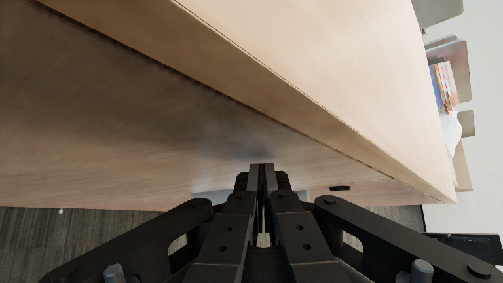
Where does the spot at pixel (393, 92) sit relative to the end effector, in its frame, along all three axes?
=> The spot at pixel (393, 92) is 9.7 cm right, 4.4 cm up and 6.3 cm forward.
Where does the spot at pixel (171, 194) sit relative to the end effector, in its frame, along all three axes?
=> The spot at pixel (171, 194) is 12.2 cm left, 11.2 cm down and 19.4 cm forward.
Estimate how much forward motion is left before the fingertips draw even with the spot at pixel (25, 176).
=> That'd be 6.2 cm.
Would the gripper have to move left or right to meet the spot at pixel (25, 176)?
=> Easy: left.
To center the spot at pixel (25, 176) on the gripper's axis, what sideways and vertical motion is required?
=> The sideways and vertical offset from the gripper's axis to the spot at pixel (25, 176) is 19.5 cm left and 2.6 cm down.
